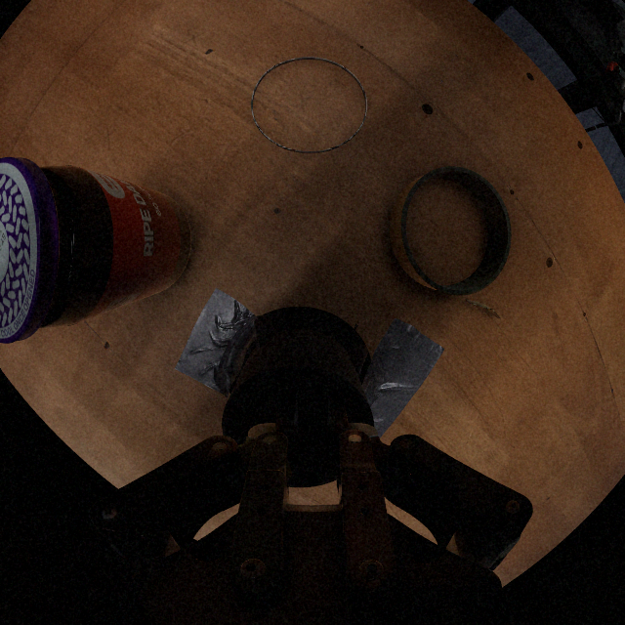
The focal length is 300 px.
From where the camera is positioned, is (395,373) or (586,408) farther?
(586,408)

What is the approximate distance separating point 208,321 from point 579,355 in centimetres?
34.4

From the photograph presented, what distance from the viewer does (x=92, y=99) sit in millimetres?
159

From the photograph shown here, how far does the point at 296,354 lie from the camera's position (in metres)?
0.15

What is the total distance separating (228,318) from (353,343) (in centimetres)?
8.7

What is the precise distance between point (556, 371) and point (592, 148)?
0.747ft

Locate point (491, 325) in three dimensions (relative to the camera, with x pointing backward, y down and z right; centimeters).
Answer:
(-20.9, 1.0, 14.0)

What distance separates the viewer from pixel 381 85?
16.9 cm

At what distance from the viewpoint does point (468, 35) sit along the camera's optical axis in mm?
156

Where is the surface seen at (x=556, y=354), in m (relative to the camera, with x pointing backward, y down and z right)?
(-0.218, 0.040, 0.228)

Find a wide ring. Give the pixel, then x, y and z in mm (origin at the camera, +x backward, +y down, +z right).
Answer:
[493,219], at (-181, -66, 128)

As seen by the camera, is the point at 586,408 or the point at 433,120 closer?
the point at 433,120

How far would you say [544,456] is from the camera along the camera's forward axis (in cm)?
24.5

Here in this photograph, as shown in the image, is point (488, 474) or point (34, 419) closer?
point (488, 474)

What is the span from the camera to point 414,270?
0.569 ft

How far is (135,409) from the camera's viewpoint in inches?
8.47

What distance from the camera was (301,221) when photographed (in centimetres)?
18.9

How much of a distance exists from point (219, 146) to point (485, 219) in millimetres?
196
